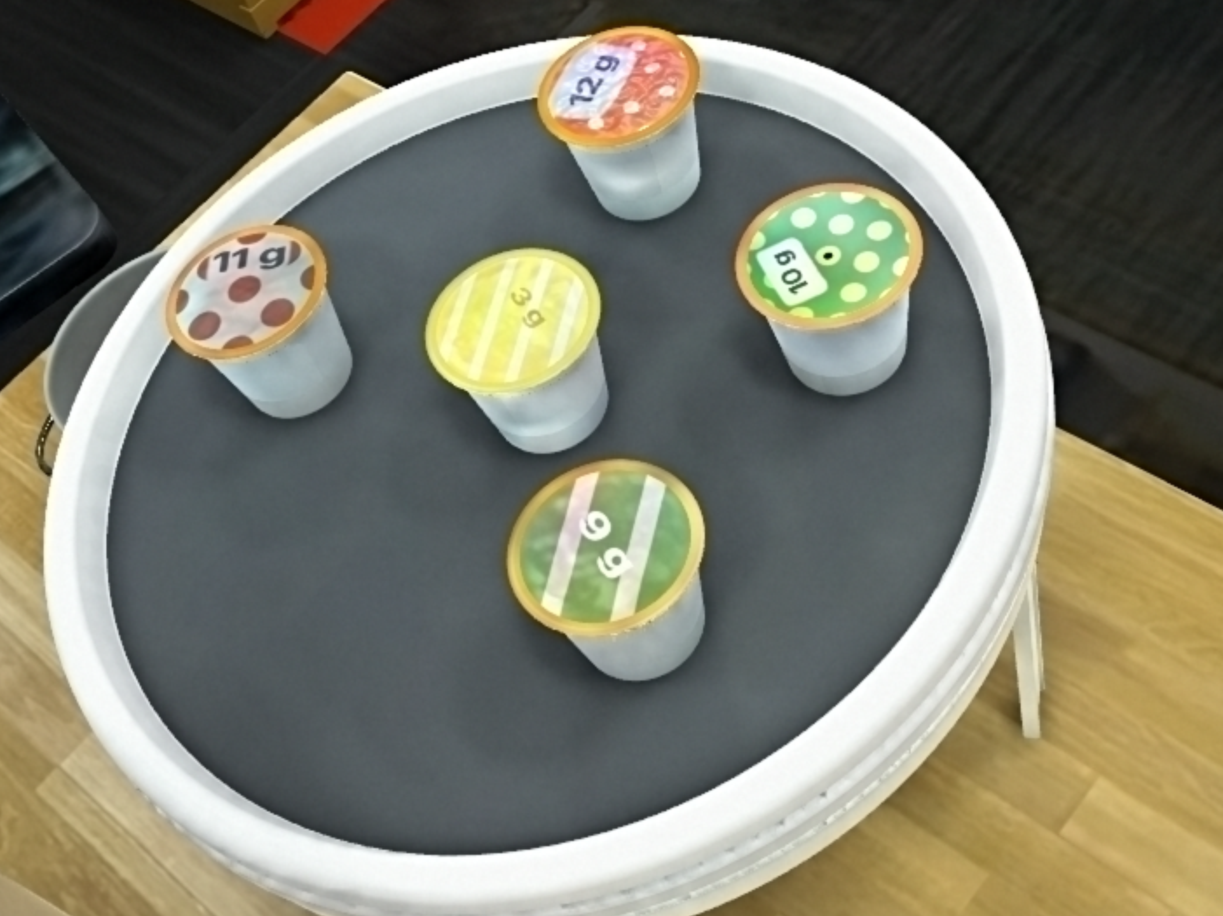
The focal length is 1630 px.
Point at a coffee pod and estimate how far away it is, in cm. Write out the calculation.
Position in the image: (630, 170)
Opposite edges: (618, 27), (618, 215)
Size in the image = 215 - 27 = 188 px
Real size ≈ 5.8 cm
Distance from the camera = focal length * real size / size in the image = 1630 * 5.8 / 188 = 50.3 cm
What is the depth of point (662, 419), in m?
0.480
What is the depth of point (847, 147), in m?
0.522
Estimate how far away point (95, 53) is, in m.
2.186
